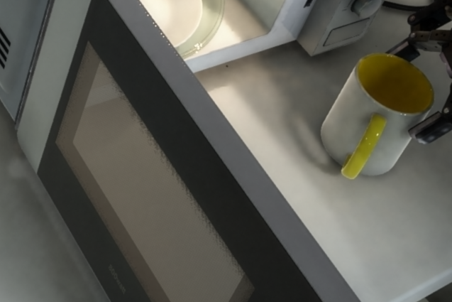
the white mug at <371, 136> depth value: 104.5 cm
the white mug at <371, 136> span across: 8.1 cm
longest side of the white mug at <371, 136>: 12.5 cm
